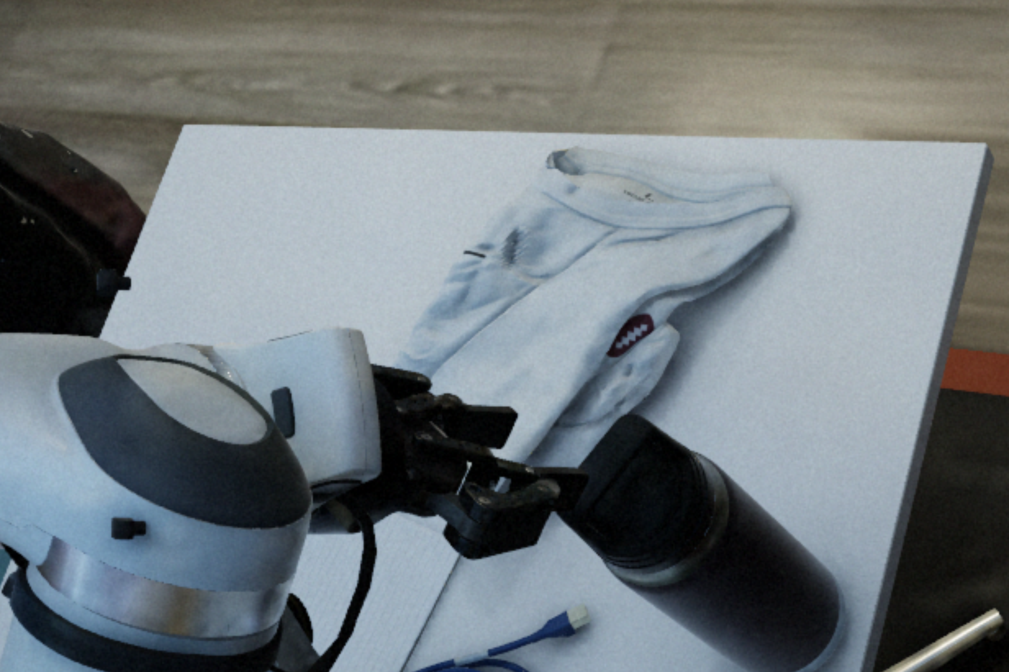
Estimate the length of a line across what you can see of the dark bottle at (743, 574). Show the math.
Physical size: about 8.3 cm
Opposite edges: (695, 635), (782, 527)
Size in the image = sqrt((782 - 695)^2 + (635 - 527)^2) = 139 px
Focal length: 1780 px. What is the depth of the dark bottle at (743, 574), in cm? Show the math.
Depth = focal length * physical size / size in the image = 1780 * 8.3 / 139 = 106.3 cm
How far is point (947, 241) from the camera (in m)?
1.212
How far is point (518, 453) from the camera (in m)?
1.242
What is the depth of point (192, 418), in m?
0.636
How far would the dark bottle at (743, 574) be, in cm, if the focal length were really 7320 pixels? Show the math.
Depth = focal length * physical size / size in the image = 7320 * 8.3 / 139 = 437.1 cm
